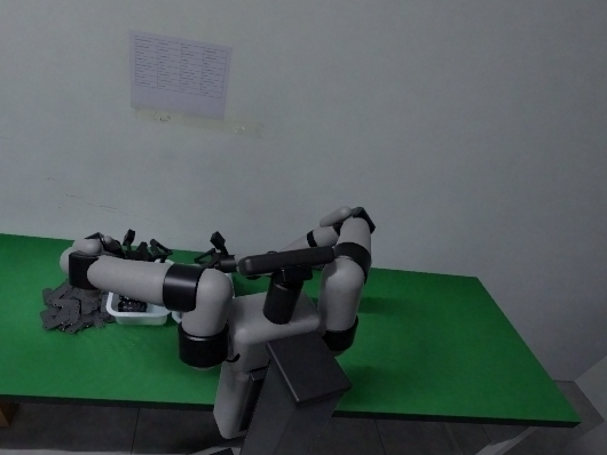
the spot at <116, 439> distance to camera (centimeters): 149
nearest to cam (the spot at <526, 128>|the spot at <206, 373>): spot at <206, 373>
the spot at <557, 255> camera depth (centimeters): 192
